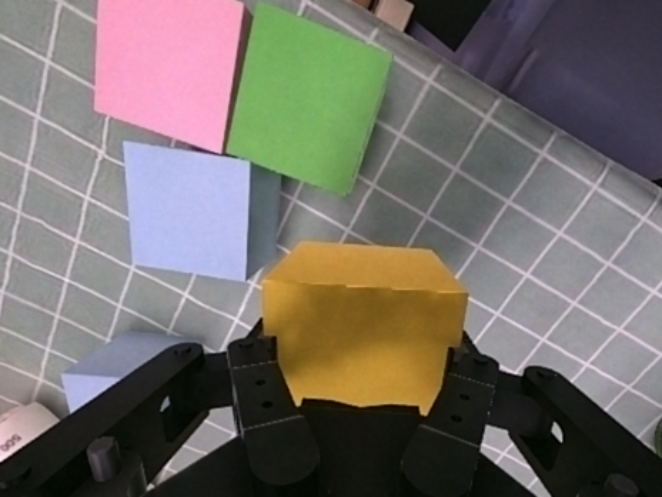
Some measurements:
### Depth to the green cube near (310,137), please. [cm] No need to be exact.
18 centimeters

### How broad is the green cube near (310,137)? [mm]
72 millimeters

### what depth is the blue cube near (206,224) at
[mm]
194 millimeters

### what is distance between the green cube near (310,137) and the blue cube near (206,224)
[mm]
77 millimeters

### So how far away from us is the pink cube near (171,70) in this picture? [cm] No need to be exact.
17 centimeters

